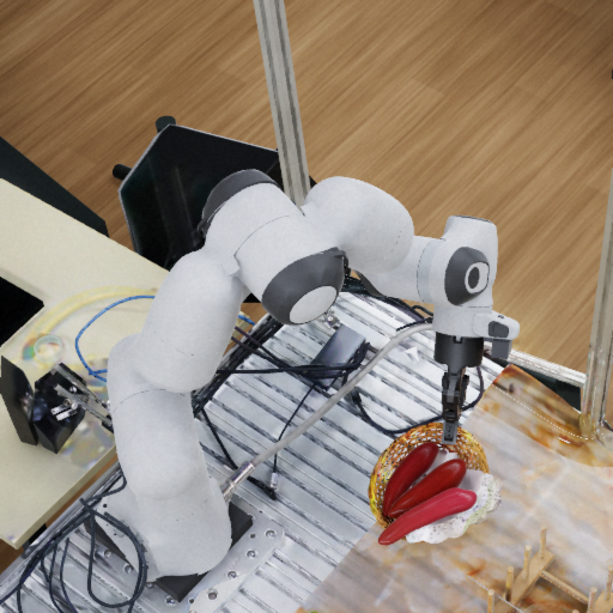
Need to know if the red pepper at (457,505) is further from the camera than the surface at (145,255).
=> no
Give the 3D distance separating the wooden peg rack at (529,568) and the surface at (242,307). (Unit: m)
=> 1.52 meters
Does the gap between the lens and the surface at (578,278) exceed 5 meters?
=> no
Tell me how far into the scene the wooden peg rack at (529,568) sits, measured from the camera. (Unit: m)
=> 2.18 meters
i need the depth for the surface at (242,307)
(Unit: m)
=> 3.56 meters
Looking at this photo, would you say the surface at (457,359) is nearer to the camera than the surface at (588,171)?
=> yes
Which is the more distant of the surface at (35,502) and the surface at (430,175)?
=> the surface at (430,175)
